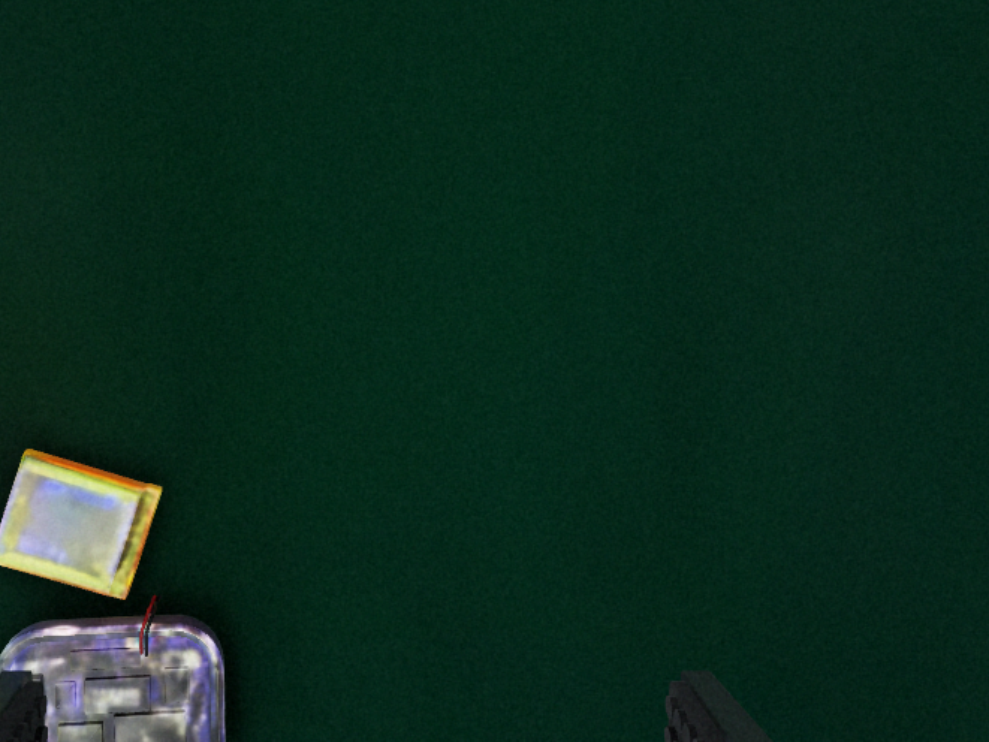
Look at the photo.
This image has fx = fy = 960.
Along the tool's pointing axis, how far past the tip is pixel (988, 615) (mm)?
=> 78
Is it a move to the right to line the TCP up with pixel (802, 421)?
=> Yes
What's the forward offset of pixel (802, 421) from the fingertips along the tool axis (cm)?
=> 7.5
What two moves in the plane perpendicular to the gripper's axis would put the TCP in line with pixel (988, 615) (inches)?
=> 6.2 right, then 0.8 down
